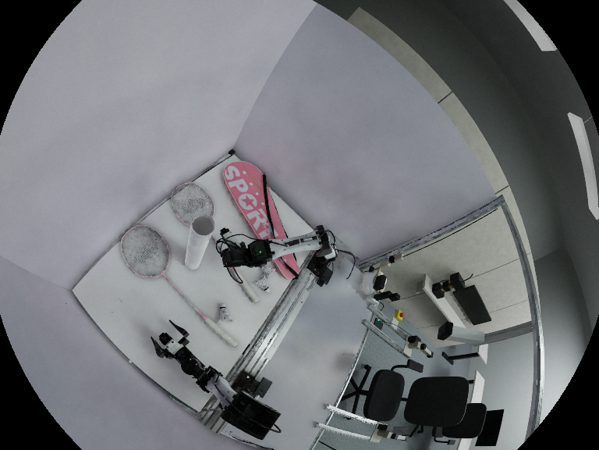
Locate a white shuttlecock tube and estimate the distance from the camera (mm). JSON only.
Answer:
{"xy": [200, 244], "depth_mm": 573}

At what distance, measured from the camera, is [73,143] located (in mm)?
251

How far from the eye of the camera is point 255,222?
1042 millimetres

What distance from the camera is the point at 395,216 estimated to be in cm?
99.8

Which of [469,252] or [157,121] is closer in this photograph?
[157,121]

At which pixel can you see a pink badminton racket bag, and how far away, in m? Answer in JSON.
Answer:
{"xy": [251, 184], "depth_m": 1.123}

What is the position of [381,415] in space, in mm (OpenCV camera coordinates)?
(686, 1582, 1205)

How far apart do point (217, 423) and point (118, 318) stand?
56.8 centimetres

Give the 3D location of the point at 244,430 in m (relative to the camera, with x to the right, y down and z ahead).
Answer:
(-0.129, 0.482, 0.329)

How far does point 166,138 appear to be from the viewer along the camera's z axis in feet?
1.903

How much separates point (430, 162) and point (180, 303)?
3.817ft

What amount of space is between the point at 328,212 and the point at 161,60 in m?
1.047

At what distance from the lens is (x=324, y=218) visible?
48.83 inches

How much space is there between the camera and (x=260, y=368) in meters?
0.775

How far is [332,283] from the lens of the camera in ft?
3.795

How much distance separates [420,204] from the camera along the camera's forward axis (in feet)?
2.918

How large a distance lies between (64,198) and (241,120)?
34.61 inches

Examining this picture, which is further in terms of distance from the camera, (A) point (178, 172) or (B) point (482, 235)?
(B) point (482, 235)
